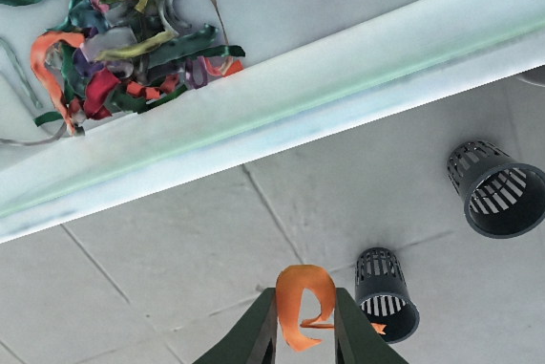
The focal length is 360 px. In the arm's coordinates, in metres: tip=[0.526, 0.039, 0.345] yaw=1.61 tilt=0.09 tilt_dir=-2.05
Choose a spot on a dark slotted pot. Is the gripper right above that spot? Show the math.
Dark slotted pot: at (536, 203)
Going straight down, the gripper lands at: (334, 101)
Offset right in the image ≈ 0.203 m
Offset up in the image ≈ -0.080 m
Image right, in the arm's axes = (cos(yaw), sin(yaw)) = (cos(1.61), sin(1.61)) = (-0.039, 0.999)
Image up, in the arm's axes = (-sin(yaw), cos(yaw)) = (-0.999, -0.039)
Move = offset right · image right + offset up · image up = 0.203 · (-0.039, 0.999) + (-0.080) · (-0.999, -0.039) = (0.072, 0.206) m
Goal = tip + move = (0.526, 0.039) + (0.072, 0.206) = (0.598, 0.245) m
Distance to move = √(0.072² + 0.206²) = 0.218 m
Lined up (within 0.02 m)? 0.218 ≥ 0.02, so no
